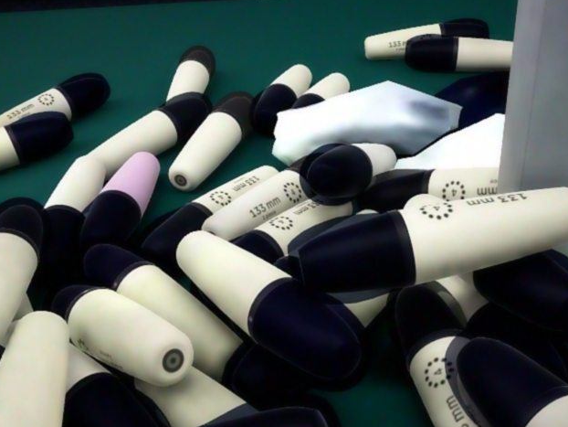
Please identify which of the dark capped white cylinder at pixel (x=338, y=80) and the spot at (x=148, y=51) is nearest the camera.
the dark capped white cylinder at pixel (x=338, y=80)
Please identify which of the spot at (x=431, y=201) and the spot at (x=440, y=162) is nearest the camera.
the spot at (x=431, y=201)
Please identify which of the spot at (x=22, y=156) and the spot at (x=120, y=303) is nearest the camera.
the spot at (x=120, y=303)
